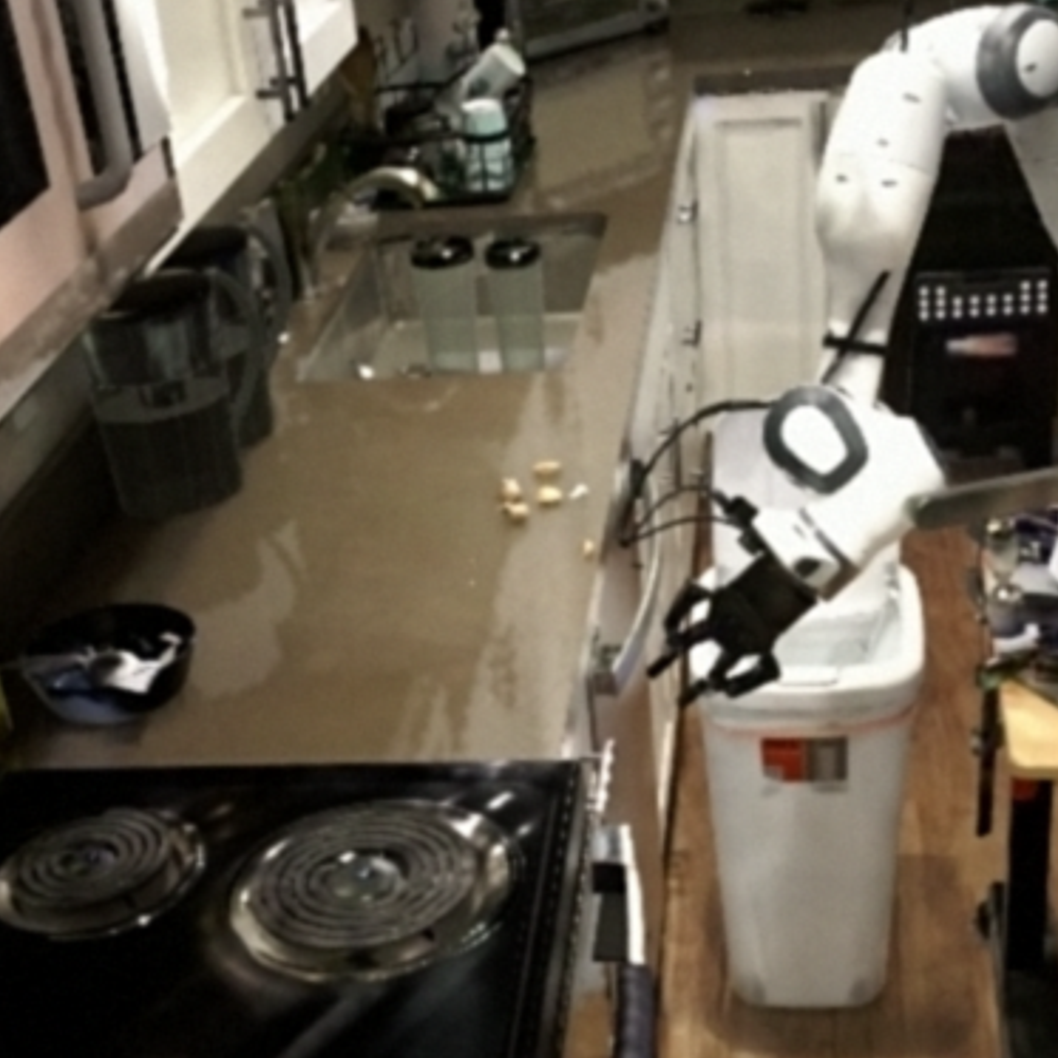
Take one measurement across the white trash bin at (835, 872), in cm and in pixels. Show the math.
Physical span ≈ 25.0 cm
Edges: (717, 869), (896, 861)
Span in pixels = √((896 - 717)² + (869 - 861)²) = 179 px
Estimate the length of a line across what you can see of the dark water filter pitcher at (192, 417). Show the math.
Physical span ≈ 23.7 cm
Edges: (162, 318), (218, 503)
Span in pixels = √((218 - 162)² + (503 - 318)²) = 193 px
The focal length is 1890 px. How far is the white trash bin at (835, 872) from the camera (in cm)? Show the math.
Depth = focal length × physical span / span in pixels = 1890 × 25.0 / 179 = 264.0 cm
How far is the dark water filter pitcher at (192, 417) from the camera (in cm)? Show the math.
Depth = focal length × physical span / span in pixels = 1890 × 23.7 / 193 = 232.1 cm
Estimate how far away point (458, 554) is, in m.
2.087
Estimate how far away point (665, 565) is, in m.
3.078
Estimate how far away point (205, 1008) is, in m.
1.451
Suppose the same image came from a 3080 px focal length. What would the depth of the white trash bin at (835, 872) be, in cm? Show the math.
Depth = focal length × physical span / span in pixels = 3080 × 25.0 / 179 = 430.2 cm
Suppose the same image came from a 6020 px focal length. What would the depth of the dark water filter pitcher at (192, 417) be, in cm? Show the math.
Depth = focal length × physical span / span in pixels = 6020 × 23.7 / 193 = 739.2 cm
